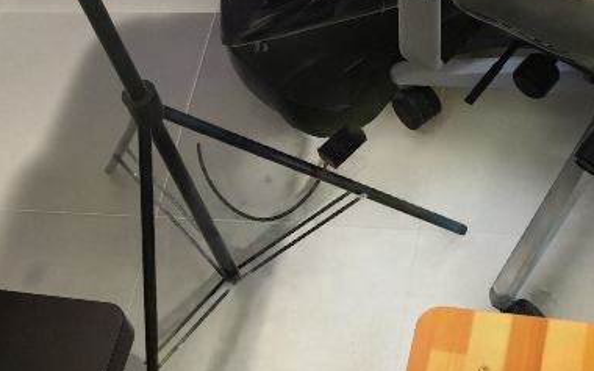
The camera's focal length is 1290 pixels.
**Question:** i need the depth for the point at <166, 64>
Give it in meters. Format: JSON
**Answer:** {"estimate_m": 2.09}

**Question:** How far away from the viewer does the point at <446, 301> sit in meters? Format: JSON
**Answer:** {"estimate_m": 1.73}

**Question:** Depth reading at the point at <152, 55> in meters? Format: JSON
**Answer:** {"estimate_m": 2.11}

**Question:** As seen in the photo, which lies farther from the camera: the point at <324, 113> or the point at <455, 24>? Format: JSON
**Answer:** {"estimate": "point at <324, 113>"}

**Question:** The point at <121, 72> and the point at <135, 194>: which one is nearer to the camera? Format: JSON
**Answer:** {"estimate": "point at <121, 72>"}

